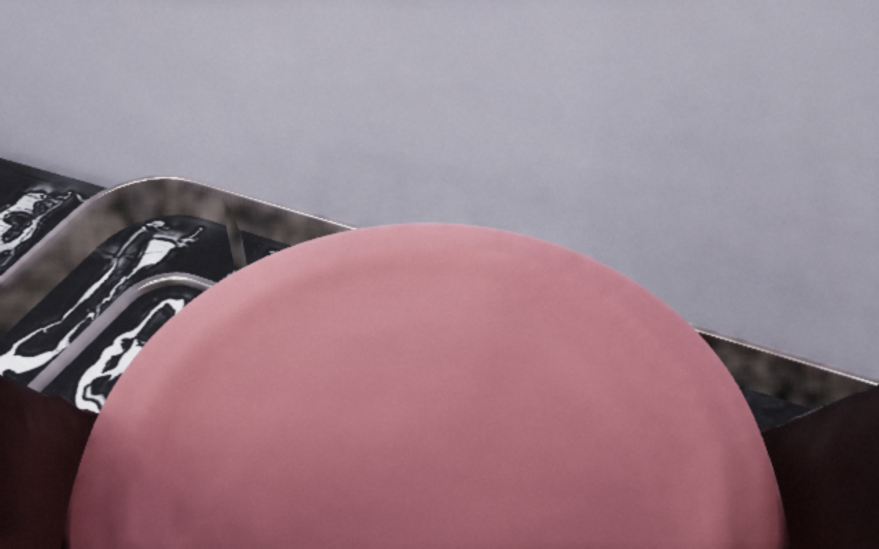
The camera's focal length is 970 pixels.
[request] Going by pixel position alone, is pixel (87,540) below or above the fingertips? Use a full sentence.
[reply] In the image, pixel (87,540) is below the fingertips.
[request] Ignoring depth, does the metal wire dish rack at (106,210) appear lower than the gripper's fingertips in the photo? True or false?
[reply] False.
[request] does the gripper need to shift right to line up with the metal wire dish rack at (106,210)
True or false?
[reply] false
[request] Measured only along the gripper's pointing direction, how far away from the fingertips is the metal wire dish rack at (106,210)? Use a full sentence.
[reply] Looking down the gripper's axis, the fingertips are behind the metal wire dish rack at (106,210) by 163 mm.
